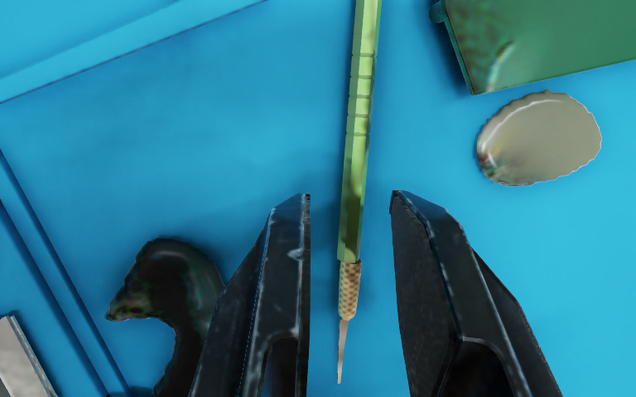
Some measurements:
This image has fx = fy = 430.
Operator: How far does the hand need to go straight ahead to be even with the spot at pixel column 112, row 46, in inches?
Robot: Roughly 0.8 in.
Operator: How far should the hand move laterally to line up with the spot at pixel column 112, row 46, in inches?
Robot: Best guess: 2.3 in left.
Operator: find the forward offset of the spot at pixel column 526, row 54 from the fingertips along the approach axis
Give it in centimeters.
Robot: I'd say 2.2 cm.
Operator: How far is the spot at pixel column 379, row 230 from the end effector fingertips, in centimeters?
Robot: Approximately 2.6 cm.
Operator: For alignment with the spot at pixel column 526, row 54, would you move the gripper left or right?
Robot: It's right for the spot at pixel column 526, row 54.
